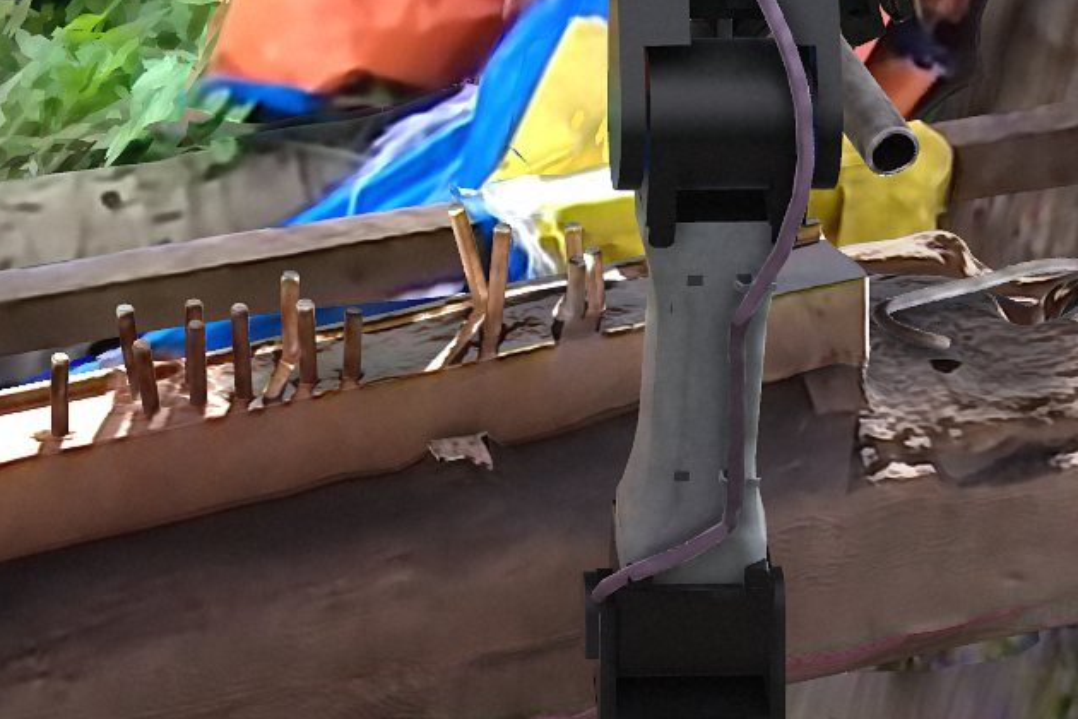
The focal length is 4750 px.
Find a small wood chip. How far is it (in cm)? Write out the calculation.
Pixel: (456, 447)
Edge pixels: (436, 457), (489, 450)
Size in pixels = sqrt((489 - 436)**2 + (457 - 450)**2) = 53 px
True size ~ 2.7 cm
Distance = focal length * true size / size in pixels = 4750 * 2.7 / 53 = 242.0 cm
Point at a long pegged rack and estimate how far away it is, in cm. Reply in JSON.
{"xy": [82, 449], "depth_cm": 230.2}
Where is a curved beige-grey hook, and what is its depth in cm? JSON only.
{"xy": [928, 293], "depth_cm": 250.8}
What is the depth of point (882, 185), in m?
3.058
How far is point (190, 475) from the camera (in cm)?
233.5
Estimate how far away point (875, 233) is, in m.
3.053
